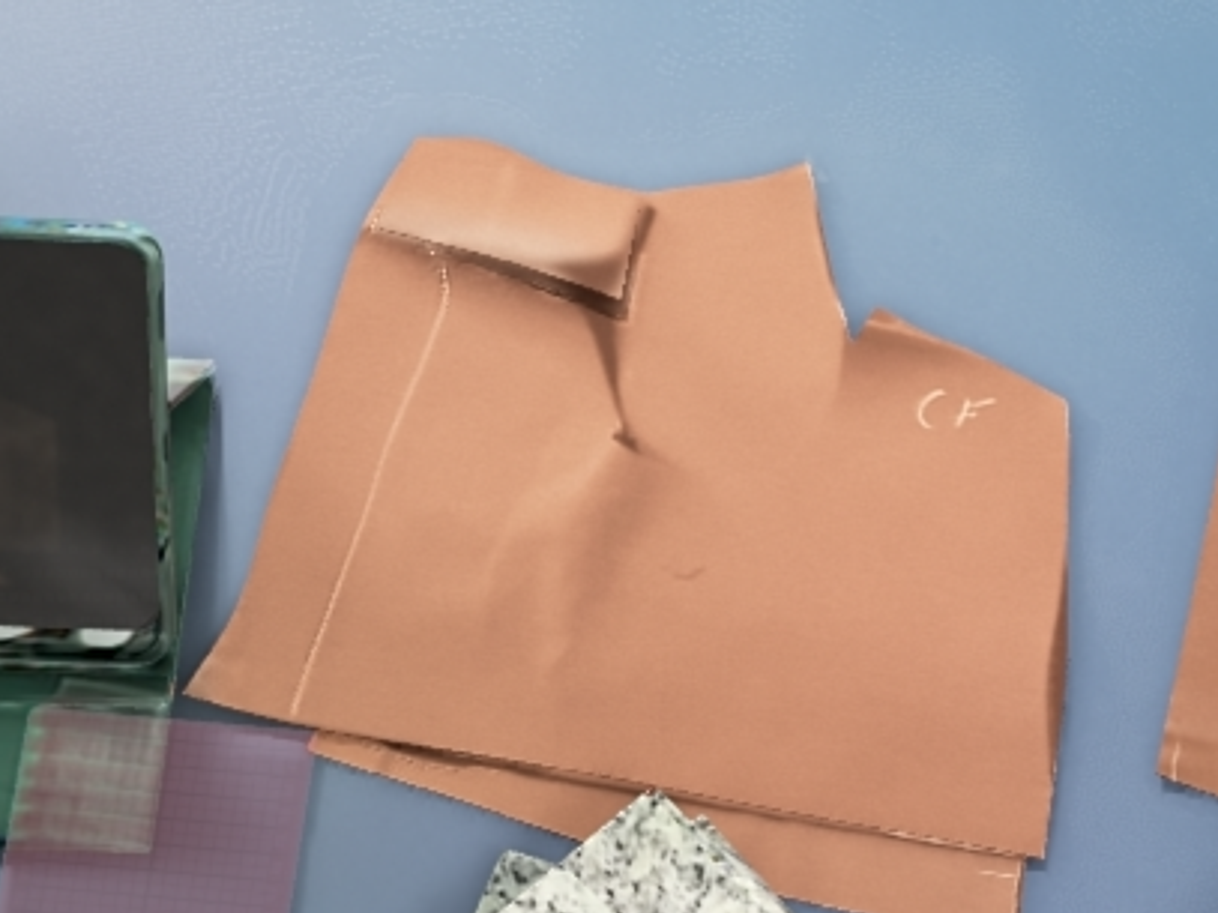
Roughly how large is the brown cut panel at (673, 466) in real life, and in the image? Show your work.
Real size ≈ 27.4 cm
Edge pixels: (305, 401), (1068, 536)
Size in the image = √((1068 − 305)² + (536 − 401)²) = 775 px
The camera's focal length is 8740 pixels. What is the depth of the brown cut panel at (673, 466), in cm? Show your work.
Distance from the camera = focal length × real size / size in the image = 8740 × 27.4 / 775 = 309.0 cm
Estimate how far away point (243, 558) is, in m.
3.056
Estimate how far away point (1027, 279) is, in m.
3.109
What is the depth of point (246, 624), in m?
3.040
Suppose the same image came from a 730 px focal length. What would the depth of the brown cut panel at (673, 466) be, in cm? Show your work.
Distance from the camera = focal length × real size / size in the image = 730 × 27.4 / 775 = 25.8 cm
